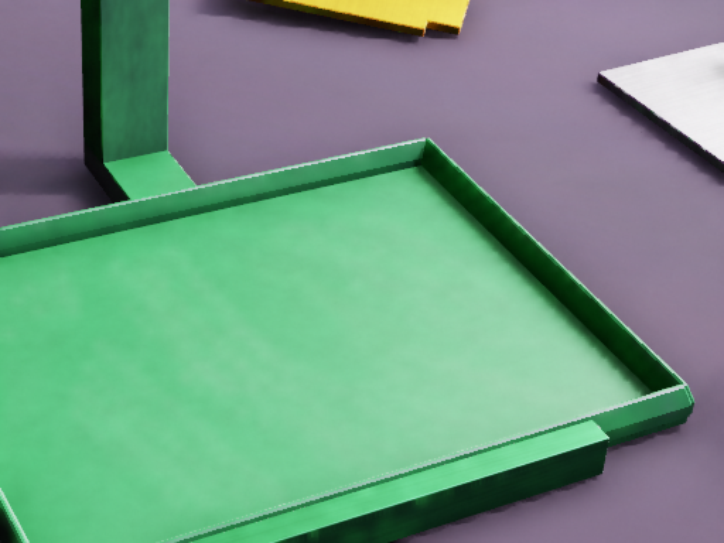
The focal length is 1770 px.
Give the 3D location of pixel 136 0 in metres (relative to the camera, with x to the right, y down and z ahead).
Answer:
(-0.048, -0.058, 0.379)

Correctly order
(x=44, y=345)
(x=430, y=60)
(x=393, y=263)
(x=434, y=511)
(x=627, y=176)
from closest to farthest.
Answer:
(x=434, y=511), (x=44, y=345), (x=393, y=263), (x=627, y=176), (x=430, y=60)

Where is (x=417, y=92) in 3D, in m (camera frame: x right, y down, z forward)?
(0.014, -0.046, 0.452)

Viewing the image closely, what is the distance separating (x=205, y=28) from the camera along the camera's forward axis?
47.3 centimetres

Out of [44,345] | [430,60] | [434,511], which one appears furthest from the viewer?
[430,60]

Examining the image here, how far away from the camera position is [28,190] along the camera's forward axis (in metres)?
0.401

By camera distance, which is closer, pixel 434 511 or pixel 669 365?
pixel 434 511

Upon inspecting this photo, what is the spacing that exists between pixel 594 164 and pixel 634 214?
0.074 feet

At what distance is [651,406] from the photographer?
0.338 meters

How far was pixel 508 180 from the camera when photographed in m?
0.420

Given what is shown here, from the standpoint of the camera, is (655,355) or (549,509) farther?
(655,355)

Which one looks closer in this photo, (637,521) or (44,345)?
(637,521)

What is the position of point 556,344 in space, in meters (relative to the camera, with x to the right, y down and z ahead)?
(0.040, 0.015, 0.360)

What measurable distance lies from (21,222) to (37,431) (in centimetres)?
7.7

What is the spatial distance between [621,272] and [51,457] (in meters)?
0.138

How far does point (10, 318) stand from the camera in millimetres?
354

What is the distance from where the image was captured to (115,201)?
39.5 cm

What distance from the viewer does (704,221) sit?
1.347ft

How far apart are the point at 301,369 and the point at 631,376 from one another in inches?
2.59

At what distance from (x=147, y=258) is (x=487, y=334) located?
7.4 centimetres

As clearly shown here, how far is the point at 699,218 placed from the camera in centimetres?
41.1

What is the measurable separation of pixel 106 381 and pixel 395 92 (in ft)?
0.467

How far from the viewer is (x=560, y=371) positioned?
0.352m
